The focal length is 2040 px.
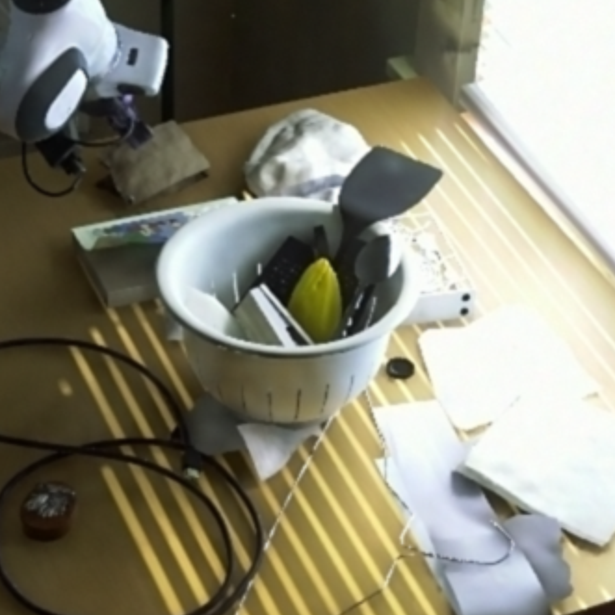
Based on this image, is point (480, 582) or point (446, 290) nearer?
point (480, 582)

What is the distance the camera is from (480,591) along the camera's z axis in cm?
190.4

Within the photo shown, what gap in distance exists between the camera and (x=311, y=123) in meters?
2.465

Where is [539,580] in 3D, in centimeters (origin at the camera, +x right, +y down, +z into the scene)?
(22.0, 25.8, 192.2)

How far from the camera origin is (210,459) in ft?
6.706

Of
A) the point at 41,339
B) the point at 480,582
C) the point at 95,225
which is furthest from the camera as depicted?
the point at 95,225

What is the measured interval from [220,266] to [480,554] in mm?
425

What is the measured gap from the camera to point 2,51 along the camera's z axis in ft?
6.881

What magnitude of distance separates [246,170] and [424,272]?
0.894 ft

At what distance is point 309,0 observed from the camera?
3038 mm

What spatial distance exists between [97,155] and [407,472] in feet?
1.966

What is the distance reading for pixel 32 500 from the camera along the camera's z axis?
1964 millimetres

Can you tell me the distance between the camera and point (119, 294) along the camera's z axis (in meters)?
2.231

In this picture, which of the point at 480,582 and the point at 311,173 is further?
the point at 311,173

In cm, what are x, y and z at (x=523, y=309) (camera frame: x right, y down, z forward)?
(24.0, 0.2, 226.6)

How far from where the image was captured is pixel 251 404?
2024 millimetres

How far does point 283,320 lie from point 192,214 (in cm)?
22.2
